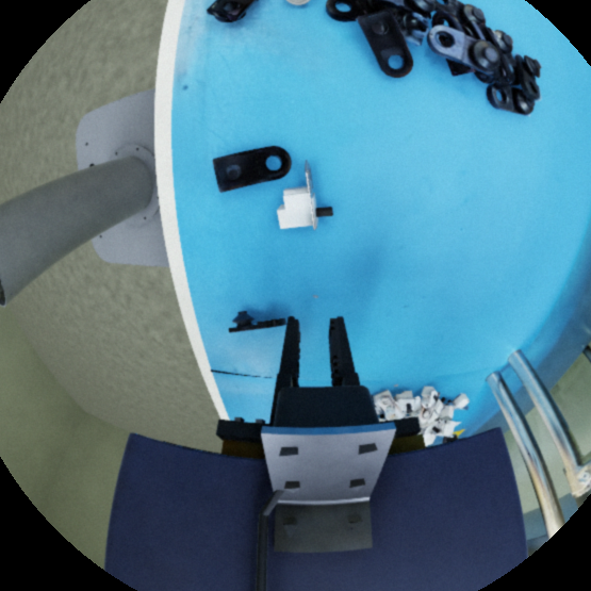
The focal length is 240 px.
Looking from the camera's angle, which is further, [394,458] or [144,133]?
[144,133]

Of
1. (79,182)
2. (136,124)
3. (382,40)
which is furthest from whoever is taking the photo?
(136,124)

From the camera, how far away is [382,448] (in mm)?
44

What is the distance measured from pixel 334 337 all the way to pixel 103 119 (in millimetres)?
866

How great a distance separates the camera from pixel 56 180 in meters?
0.280

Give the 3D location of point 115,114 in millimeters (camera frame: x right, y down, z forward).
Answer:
(-537, -508, 431)

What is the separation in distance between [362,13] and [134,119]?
0.702m

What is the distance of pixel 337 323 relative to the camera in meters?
0.128

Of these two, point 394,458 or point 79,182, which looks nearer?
point 394,458

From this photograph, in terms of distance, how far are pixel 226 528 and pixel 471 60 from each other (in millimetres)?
228

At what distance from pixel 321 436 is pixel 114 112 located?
86.0cm

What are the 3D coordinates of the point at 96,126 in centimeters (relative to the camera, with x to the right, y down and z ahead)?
(-62.8, -50.1, 44.1)

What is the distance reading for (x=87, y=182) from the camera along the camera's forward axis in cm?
34.0

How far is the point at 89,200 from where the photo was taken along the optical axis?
0.348 m

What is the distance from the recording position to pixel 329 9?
0.216 feet

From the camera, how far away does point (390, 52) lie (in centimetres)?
7.8

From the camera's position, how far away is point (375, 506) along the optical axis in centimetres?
5.1
